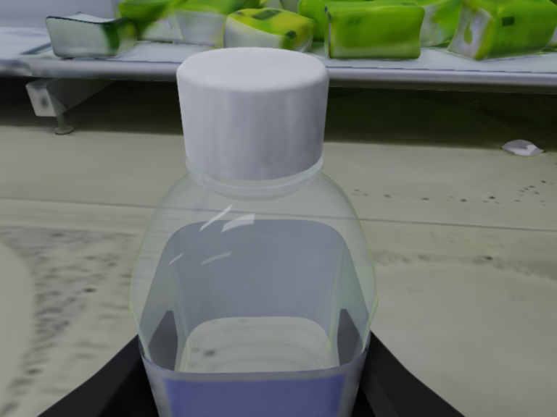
Euclidean the green block at pixel (365, 30)–the crumpled white scrap at pixel (529, 150) ... 285 millimeters
farther from lens, the green block at pixel (365, 30) or the spot at (373, 245) ... the green block at pixel (365, 30)
the crumpled white scrap at pixel (529, 150) z-depth ... 525 millimeters
the spot at (64, 263) to the spot at (84, 390) dist ... 308 millimeters
lens-to-spot at (64, 263) distance ... 339 millimeters
